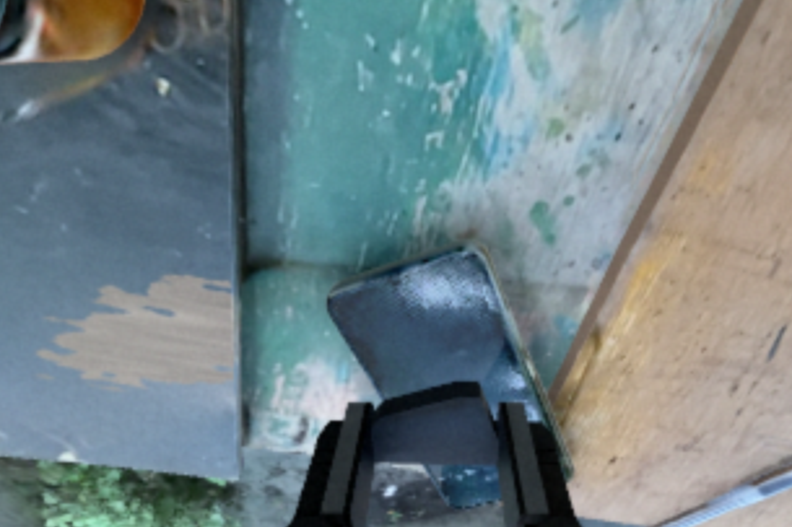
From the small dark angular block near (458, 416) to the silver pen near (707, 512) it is 25 cm.
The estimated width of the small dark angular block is 3 cm.
